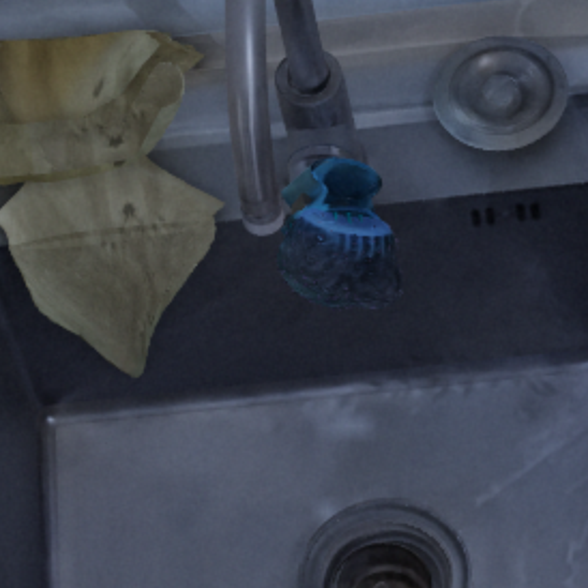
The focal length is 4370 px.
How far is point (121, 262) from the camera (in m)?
2.772
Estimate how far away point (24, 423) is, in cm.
286.8
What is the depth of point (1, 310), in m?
2.815
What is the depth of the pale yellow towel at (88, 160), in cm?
292.2
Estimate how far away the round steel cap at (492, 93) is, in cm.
277.2
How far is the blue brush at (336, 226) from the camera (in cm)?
269.8
